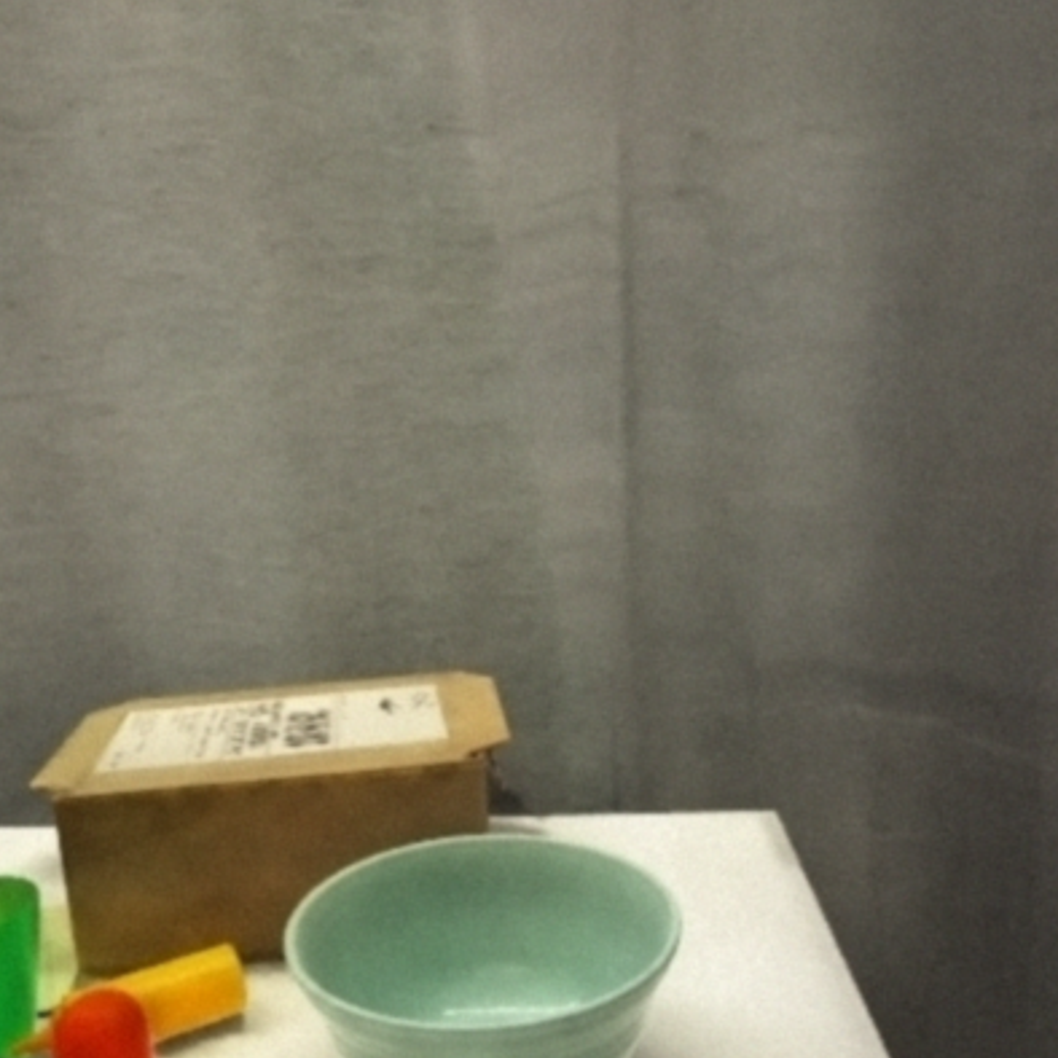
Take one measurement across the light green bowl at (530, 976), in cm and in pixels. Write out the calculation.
Real size ~ 15.9 cm
Opposite edges: (314, 891), (633, 1051)
Size in the image = sqrt((633 - 314)**2 + (1051 - 891)**2) = 357 px
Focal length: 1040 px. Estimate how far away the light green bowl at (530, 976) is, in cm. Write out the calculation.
Depth = focal length * real size / size in the image = 1040 * 15.9 / 357 = 46.3 cm
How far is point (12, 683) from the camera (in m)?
1.027
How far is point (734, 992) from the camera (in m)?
0.532
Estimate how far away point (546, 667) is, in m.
1.001
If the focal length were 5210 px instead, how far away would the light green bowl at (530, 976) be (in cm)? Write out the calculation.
Depth = focal length * real size / size in the image = 5210 * 15.9 / 357 = 232.0 cm
